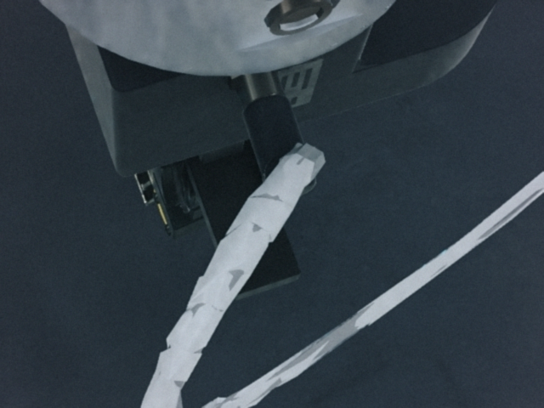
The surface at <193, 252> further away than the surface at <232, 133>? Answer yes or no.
yes
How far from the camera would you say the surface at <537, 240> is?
approx. 72 centimetres
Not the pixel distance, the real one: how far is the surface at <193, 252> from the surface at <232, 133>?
approx. 35 centimetres
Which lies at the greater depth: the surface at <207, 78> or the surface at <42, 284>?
the surface at <42, 284>
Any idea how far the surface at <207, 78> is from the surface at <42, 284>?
approx. 40 centimetres
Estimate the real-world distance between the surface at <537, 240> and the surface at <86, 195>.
approx. 24 centimetres
